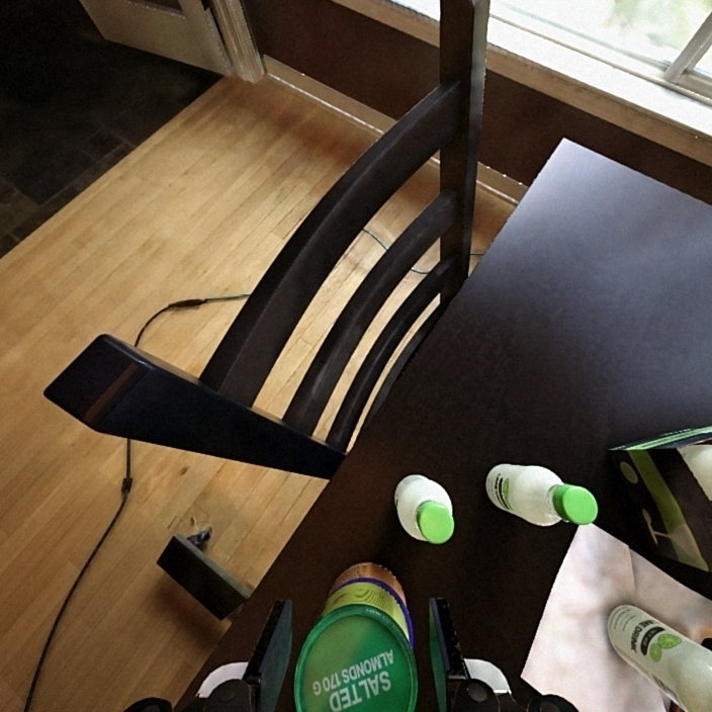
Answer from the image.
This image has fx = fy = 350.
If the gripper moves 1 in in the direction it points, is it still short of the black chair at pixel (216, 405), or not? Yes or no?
Yes
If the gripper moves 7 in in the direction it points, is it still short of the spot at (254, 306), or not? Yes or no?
No
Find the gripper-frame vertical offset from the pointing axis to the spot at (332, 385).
Up by 3.0 in
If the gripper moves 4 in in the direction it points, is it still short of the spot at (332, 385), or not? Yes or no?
Yes
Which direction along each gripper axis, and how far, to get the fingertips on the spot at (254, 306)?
Left by 3.1 in, up by 5.6 in and forward by 3.1 in
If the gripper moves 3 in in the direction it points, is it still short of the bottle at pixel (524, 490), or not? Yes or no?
Yes
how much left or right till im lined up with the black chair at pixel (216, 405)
Left by 3.6 in
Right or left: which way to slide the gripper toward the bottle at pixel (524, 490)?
Right
